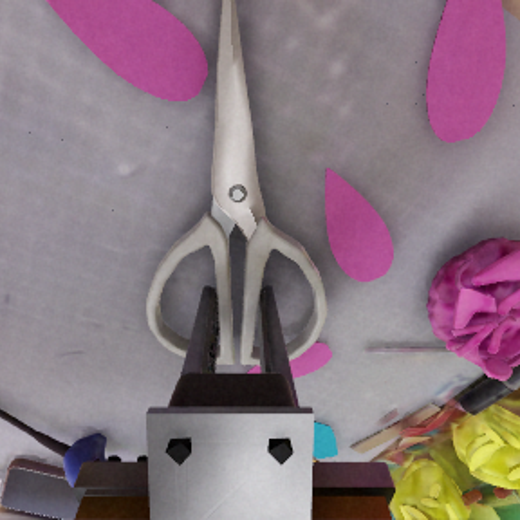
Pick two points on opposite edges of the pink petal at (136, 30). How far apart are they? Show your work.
True size ~ 2.7 cm
Endpoints: (107, 66), (158, 4)
Apparent size = sqrt((158 - 107)**2 + (66 - 4)**2) = 80 px
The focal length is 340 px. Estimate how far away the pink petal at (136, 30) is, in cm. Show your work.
Distance from the camera = focal length * true size / apparent size = 340 * 2.7 / 80 = 11.5 cm
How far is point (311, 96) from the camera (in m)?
0.128
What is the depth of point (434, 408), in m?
0.226
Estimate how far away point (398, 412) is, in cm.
23.4
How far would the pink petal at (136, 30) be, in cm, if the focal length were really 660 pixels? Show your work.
Distance from the camera = focal length * true size / apparent size = 660 * 2.7 / 80 = 22.3 cm
